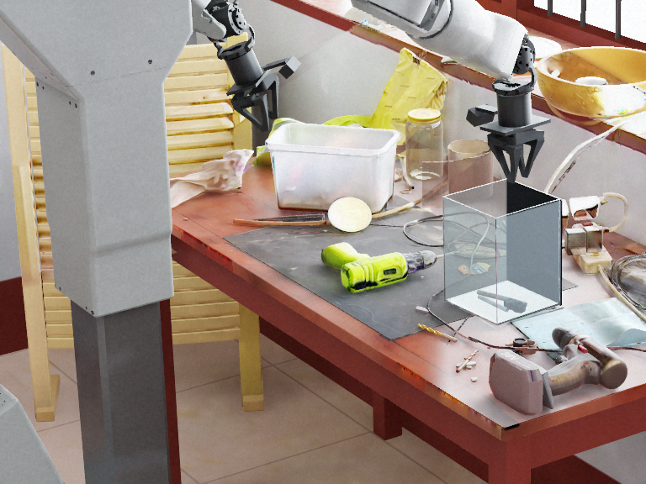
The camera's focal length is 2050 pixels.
From the viewpoint of this photo, the green cordless drill at (385,269) is 3.7 m away.
Of the transparent box at (485,251) and the white plastic storage bin at (297,151), the one with the larger depth is the white plastic storage bin.
The image puts the clear jar at (423,135) at a depth of 4.2 m.
The vector from the transparent box at (485,251) to the clear jar at (423,135) has a length of 0.7 m.
Looking at the surface at (173,446) and the surface at (74,209), the one further back is the surface at (173,446).
